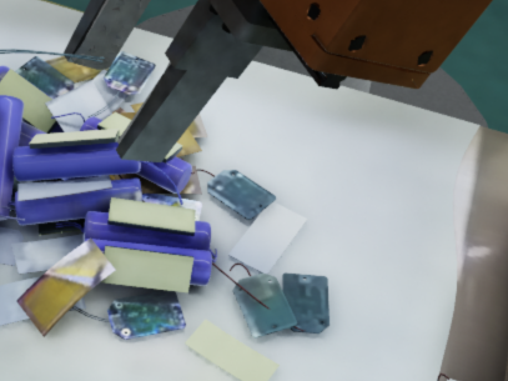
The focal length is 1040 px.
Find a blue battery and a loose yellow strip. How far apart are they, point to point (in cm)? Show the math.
Blue battery: at (63, 163), depth ≈ 54.8 cm
Loose yellow strip: at (246, 364), depth ≈ 51.6 cm
Difference in the image plane ≈ 13.9 cm
Depth difference = 54.8 - 51.6 = 3.2 cm
Straight-line distance = √(difference in the image plane² + depth difference²) = √(13.9² + 3.2²) = 14.3 cm
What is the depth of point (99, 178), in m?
0.560
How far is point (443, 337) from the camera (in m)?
0.546
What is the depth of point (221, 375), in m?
0.512
